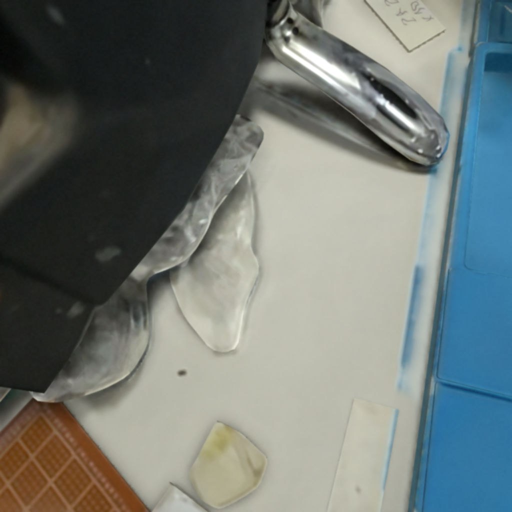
**How far should the jaws open to grab the cream small packet near x=231, y=452 (centimeters)? A rough figure will do.**
2

**What's the as-the-crow-flies distance from the cream rectangular strip near x=365, y=494 to the cream small packet near x=231, y=452 (centimeters)? A rough figure will do.**
5

